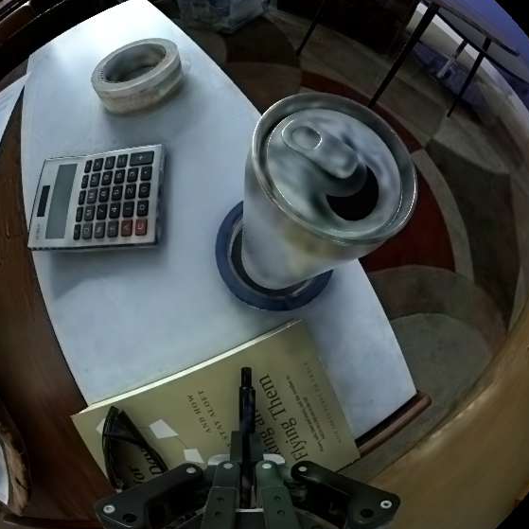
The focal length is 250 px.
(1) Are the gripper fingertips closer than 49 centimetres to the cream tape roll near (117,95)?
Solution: Yes
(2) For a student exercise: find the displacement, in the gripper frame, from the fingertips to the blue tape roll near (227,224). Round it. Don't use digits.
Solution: Left one centimetre, up sixteen centimetres, forward three centimetres
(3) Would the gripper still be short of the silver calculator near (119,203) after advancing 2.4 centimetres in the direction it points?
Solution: Yes
